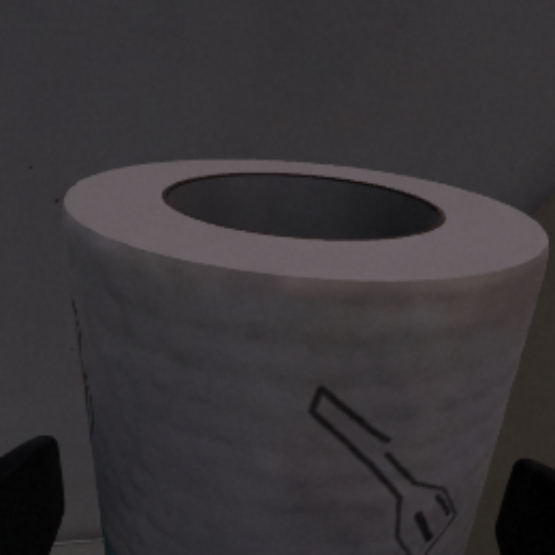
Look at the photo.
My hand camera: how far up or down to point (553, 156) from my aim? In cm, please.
6 cm up
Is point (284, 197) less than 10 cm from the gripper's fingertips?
yes
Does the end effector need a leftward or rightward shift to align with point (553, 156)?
right
